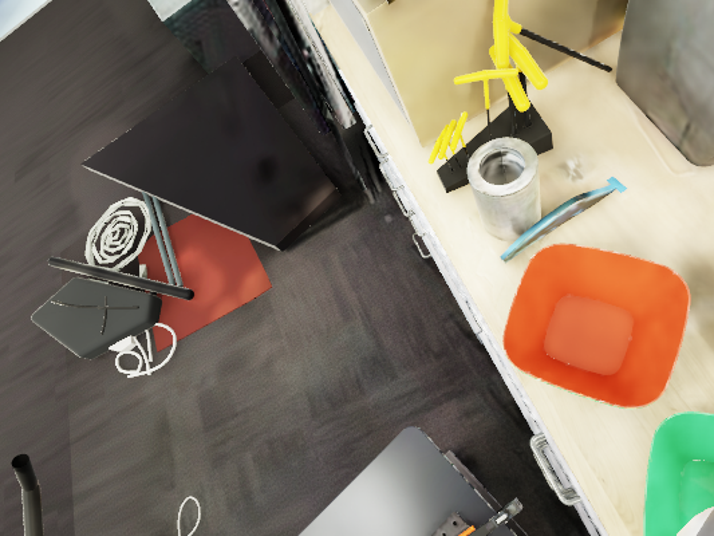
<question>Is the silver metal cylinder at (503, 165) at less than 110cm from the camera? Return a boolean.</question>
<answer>True</answer>
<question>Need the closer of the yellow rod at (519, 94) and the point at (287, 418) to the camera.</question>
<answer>The yellow rod at (519, 94).</answer>
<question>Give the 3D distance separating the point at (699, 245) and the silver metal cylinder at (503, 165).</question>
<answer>Roughly 29.7cm.</answer>
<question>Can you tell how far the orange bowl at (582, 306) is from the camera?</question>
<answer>Roughly 69.6cm.</answer>
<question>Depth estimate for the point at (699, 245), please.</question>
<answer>Roughly 68.2cm.</answer>
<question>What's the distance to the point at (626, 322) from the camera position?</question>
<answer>Roughly 66.8cm.</answer>
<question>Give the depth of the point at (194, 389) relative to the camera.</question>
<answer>Roughly 197.0cm.</answer>
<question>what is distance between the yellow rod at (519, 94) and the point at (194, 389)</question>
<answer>Roughly 177.5cm.</answer>
